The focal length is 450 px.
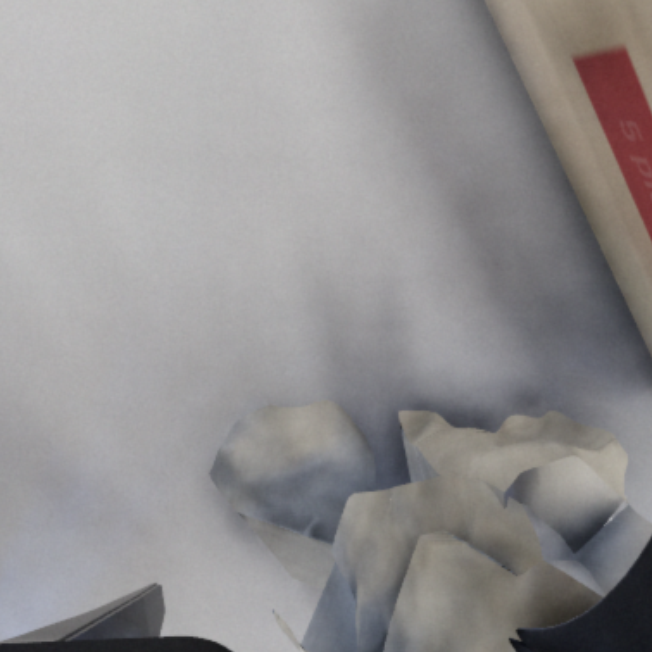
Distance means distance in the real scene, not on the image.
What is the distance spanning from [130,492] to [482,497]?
11.7cm

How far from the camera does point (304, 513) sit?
15.0 cm

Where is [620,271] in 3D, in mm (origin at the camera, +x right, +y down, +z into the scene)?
(68, -13, 111)

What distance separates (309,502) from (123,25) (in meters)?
0.142

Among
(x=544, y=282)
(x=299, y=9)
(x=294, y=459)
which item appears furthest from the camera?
(x=294, y=459)

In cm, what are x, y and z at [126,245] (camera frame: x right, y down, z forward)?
(-5.4, -2.2, 11.6)

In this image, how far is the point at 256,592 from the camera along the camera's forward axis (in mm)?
175

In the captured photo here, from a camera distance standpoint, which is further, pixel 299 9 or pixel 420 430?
pixel 420 430

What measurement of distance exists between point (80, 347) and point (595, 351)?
5.67 inches

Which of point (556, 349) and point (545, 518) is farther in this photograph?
point (556, 349)

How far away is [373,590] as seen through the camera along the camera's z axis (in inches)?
4.28

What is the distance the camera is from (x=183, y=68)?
0.097 metres

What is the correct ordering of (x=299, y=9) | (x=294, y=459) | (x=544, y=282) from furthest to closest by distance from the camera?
(x=294, y=459) > (x=544, y=282) > (x=299, y=9)

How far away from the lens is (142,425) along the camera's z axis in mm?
142

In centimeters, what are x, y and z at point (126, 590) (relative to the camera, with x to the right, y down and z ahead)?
(-7.9, 10.3, 17.8)

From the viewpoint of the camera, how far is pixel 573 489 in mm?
96

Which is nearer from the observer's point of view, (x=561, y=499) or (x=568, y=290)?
(x=561, y=499)

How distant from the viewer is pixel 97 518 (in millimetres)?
162

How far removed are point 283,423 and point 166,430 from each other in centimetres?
3.9

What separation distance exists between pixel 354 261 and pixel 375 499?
60mm

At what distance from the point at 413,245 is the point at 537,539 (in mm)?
66

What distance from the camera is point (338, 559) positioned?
0.365 ft

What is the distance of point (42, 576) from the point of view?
0.177 m
